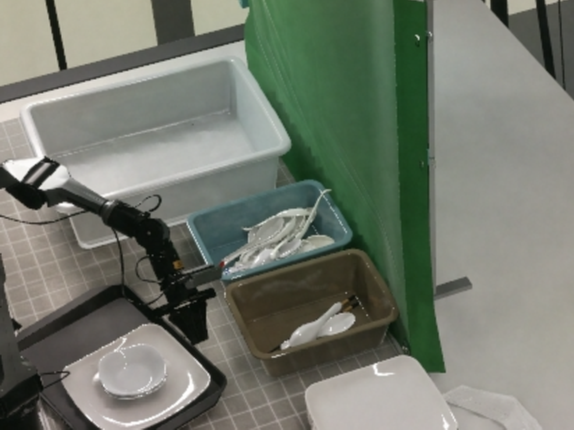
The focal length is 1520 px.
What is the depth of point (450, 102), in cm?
359.4
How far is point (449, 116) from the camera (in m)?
3.55
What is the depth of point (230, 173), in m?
3.25
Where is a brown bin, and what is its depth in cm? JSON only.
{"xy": [250, 299], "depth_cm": 302.2}
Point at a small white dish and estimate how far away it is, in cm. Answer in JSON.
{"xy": [120, 363], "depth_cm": 293.0}
